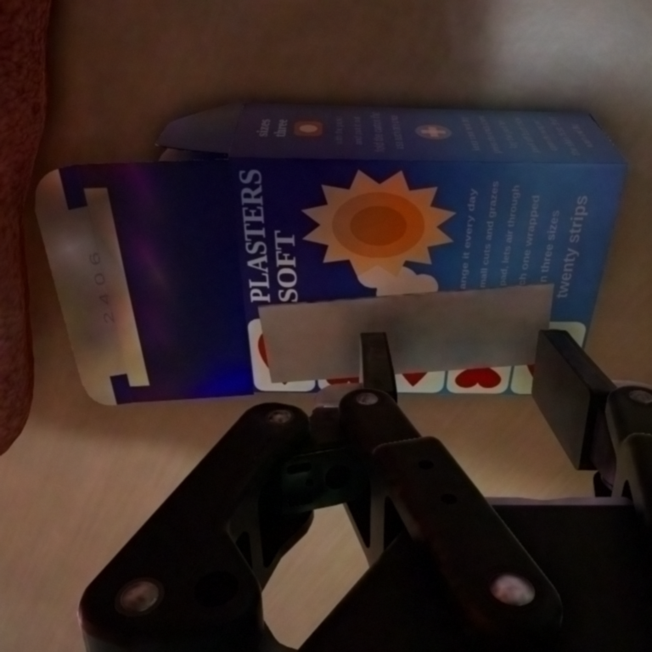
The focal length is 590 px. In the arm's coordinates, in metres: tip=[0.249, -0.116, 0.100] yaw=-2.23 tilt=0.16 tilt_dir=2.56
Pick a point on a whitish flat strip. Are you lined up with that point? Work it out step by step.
Whitish flat strip: at (415, 337)
Going straight down, the gripper lands at: (455, 346)
Gap right in the image ≈ -0.012 m
Gap up in the image ≈ 0.003 m
Image right, in the arm's axes = (cos(yaw), sin(yaw)) = (cos(-2.23), sin(-2.23)) = (-0.612, -0.790)
Image up, in the arm's axes = (-sin(yaw), cos(yaw)) = (0.790, -0.612)
Move = gap right · image right + gap up · image up = -0.012 · (-0.612, -0.790) + 0.003 · (0.790, -0.612) = (0.010, 0.008) m
New position = tip + move = (0.249, -0.116) + (0.010, 0.008) = (0.259, -0.108) m
Distance to move = √(0.010² + 0.008²) = 0.013 m
Lined up (within 0.02 m)? 0.013 < 0.02, so yes
